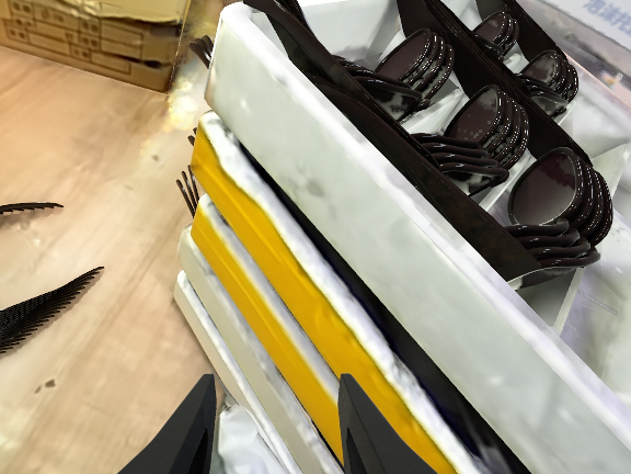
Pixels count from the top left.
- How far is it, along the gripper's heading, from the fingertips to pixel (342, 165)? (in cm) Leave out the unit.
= 8.4
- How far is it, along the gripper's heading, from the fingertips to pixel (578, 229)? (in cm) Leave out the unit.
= 11.5
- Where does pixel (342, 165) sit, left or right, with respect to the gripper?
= right
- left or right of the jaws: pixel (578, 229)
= right
